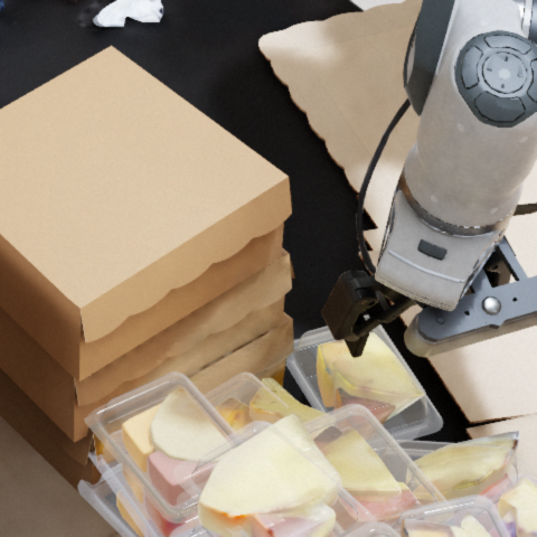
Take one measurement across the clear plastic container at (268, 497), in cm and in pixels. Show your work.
Physical size: about 10.2 cm
Edge pixels: (212, 530), (330, 462)
Apparent size = sqrt((330 - 212)^2 + (530 - 462)^2) = 136 px
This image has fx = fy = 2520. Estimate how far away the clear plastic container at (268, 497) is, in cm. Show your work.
Depth = focal length * physical size / apparent size = 2520 * 10.2 / 136 = 189.0 cm
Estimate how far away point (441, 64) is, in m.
1.790
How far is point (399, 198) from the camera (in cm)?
184.3
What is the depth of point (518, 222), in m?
2.285
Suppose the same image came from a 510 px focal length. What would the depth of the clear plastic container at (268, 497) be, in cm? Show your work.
Depth = focal length * physical size / apparent size = 510 * 10.2 / 136 = 38.2 cm
